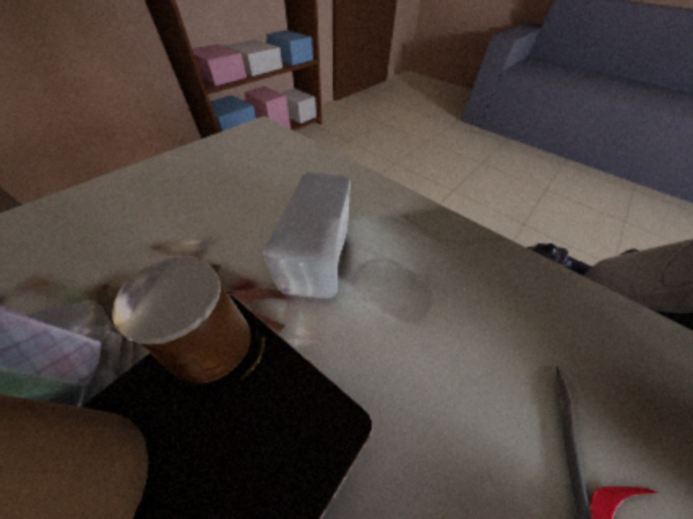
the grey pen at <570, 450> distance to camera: 19 centimetres
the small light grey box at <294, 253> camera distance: 22 centimetres
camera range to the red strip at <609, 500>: 18 centimetres
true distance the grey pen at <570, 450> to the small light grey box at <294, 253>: 26 centimetres
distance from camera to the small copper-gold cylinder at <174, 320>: 11 centimetres
